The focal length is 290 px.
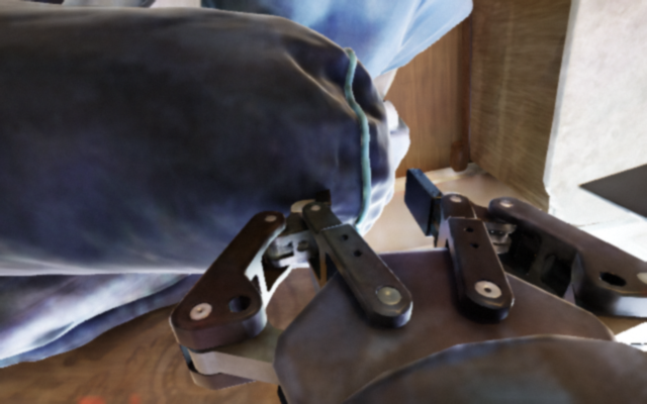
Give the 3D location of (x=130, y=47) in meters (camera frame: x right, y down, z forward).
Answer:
(-0.087, -0.070, 0.133)

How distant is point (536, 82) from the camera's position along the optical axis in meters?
0.603

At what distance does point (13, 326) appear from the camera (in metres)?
0.198

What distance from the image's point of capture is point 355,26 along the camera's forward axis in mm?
247

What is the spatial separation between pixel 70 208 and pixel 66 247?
0.027m

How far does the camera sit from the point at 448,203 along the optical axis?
0.122 m

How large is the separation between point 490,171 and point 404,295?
3.013 ft

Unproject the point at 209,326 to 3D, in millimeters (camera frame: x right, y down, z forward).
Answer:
(-28, 31, 73)

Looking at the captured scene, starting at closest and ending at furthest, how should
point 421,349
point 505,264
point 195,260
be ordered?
1. point 421,349
2. point 505,264
3. point 195,260

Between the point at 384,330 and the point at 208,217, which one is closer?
the point at 384,330

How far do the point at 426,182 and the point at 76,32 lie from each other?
179 millimetres

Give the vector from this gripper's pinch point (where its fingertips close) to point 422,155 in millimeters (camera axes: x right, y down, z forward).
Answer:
(333, -161, 895)

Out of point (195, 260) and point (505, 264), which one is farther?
point (195, 260)

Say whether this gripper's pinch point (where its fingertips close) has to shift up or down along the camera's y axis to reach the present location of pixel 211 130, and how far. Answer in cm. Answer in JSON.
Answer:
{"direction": "up", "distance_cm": 2.1}

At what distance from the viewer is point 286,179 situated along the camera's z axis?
0.136 meters

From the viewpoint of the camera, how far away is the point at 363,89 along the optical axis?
177mm

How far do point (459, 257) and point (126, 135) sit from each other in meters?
0.141

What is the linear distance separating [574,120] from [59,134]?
0.630 metres

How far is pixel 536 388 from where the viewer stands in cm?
3.5

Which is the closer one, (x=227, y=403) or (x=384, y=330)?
(x=384, y=330)

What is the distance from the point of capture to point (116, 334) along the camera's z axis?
265mm

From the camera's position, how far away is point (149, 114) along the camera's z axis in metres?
0.128

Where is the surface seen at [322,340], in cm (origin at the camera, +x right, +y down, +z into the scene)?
(0.0, 3.3, 7.0)

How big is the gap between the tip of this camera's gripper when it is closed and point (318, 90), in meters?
0.060

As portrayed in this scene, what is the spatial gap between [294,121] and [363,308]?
8.9 centimetres

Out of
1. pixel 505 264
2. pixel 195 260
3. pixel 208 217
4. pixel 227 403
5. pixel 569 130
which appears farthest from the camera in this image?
pixel 569 130

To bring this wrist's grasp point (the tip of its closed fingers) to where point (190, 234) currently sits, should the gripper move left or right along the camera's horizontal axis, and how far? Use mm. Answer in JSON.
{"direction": "left", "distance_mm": 93}
